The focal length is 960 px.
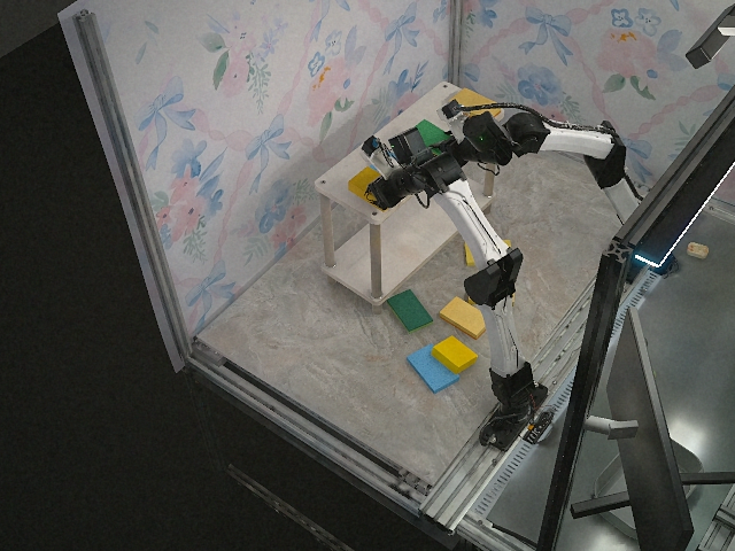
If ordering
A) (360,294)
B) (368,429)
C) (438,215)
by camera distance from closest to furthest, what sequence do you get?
(368,429) → (360,294) → (438,215)

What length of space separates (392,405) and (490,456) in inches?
10.10

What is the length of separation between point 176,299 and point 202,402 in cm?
43.1

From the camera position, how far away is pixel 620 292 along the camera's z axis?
126.3 cm

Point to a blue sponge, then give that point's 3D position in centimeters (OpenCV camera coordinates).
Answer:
(427, 370), at (14.3, 22.4, 226.2)

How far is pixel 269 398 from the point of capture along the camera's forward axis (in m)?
2.29

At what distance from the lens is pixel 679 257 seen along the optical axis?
248.9 centimetres

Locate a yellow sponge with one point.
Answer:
[456, 349]

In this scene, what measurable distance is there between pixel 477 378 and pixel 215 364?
642 mm

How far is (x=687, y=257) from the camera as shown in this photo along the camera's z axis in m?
2.49

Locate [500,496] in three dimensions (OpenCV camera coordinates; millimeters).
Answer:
(285, 474, 2051)

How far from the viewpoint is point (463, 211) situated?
6.192 feet

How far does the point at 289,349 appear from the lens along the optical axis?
233.5 centimetres

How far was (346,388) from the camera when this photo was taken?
225.3 centimetres

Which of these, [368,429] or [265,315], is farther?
[265,315]

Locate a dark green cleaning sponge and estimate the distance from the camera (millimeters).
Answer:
(417, 313), 2370 millimeters

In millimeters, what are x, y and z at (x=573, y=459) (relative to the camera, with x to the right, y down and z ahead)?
(334, 299, 1551)

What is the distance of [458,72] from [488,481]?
1361mm

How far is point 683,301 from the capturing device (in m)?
2.39

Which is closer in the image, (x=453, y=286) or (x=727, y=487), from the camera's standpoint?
(x=727, y=487)
